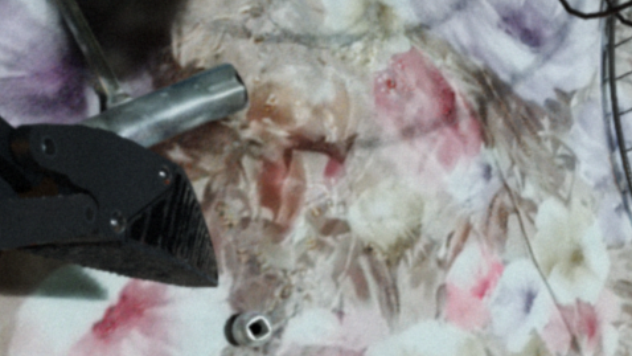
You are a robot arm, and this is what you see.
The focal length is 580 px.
(1) In the end effector's frame, what displacement reaches the surface at <126, 121>, in cm? Round it.
Solution: 6 cm to the left, 10 cm up and 4 cm forward
(2) In the end effector's frame, what displacement reaches the surface at <105, 74>, in cm? Round it.
Solution: 8 cm to the left, 12 cm up and 5 cm forward
(3) How far back from the lens is the silver socket at pixel <241, 326>, in cm? Round it.
Solution: 28 cm
(4) Does the extended centerline of the gripper come within 4 cm of the silver socket at pixel <241, 326>? Reply YES or NO.
Solution: YES
